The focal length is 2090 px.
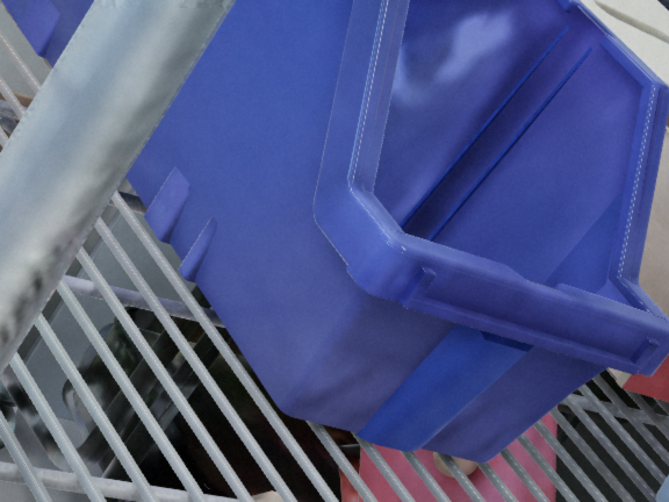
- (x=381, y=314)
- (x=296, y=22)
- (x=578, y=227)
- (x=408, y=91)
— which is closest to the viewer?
(x=381, y=314)

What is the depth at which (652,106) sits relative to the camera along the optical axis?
2.378 ft

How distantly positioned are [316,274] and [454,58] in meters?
0.175

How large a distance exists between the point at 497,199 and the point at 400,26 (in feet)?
0.437

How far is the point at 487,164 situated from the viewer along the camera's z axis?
30.39 inches

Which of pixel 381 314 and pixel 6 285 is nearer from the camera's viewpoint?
pixel 6 285

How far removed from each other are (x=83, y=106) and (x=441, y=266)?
0.209 m

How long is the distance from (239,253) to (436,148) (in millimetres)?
130

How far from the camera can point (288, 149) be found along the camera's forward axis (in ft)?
2.218

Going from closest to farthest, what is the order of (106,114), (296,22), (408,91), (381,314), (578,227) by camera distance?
(106,114) → (381,314) → (296,22) → (578,227) → (408,91)

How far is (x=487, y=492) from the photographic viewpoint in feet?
3.966

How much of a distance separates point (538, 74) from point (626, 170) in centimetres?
6.1

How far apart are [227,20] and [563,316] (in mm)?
156

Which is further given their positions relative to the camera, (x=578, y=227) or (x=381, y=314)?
(x=578, y=227)

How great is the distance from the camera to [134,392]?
62.0 cm

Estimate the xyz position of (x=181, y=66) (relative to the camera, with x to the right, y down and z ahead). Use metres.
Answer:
(-0.032, -0.038, 0.437)

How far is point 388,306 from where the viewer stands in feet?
2.101

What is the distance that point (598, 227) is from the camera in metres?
0.729

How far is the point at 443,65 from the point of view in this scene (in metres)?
0.803

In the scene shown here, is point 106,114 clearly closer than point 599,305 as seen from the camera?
Yes

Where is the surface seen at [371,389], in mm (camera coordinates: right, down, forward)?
(12, 44, 668)

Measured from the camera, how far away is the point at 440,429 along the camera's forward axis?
2.277 feet

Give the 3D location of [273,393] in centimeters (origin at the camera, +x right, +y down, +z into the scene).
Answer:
(-1.9, 4.5, 66.6)
